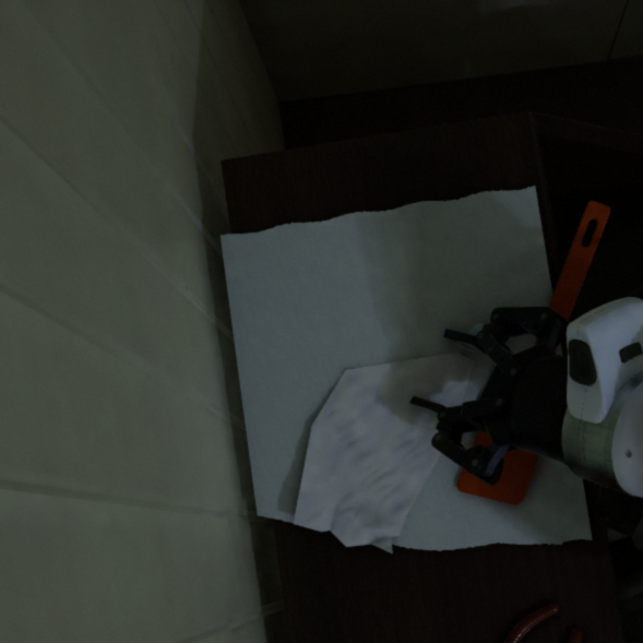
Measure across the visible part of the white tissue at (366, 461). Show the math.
Physical size ≈ 15.8 cm
Edge pixels: (335, 535), (410, 360)
Apparent size = √((410 − 335)² + (535 − 360)²) = 190 px
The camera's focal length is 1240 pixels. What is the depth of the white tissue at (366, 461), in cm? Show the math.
Distance = focal length × physical size ÷ apparent size = 1240 × 15.8 ÷ 190 = 103.1 cm
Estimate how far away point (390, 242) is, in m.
1.047
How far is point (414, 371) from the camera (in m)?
1.032
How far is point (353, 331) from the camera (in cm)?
104.0
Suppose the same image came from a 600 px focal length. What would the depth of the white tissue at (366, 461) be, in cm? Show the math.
Distance = focal length × physical size ÷ apparent size = 600 × 15.8 ÷ 190 = 49.9 cm
